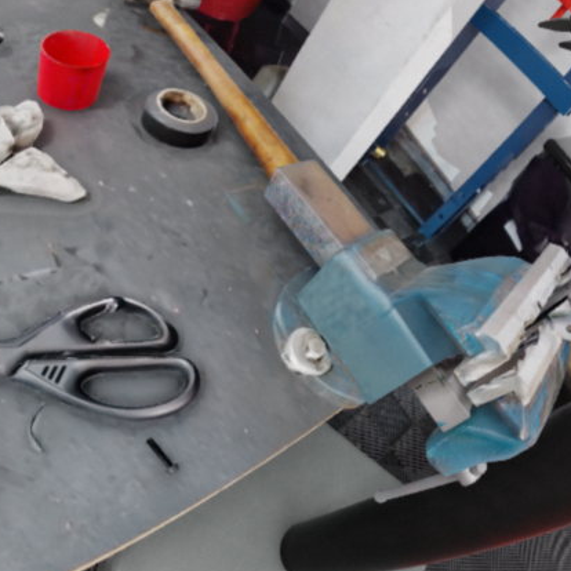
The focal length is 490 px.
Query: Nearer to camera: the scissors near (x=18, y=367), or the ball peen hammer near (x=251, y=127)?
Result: the scissors
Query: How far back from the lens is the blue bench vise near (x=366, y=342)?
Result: ~291 millimeters
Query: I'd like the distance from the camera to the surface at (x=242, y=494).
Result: ~894 millimeters
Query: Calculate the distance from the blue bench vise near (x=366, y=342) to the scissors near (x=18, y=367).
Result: ~194 millimeters
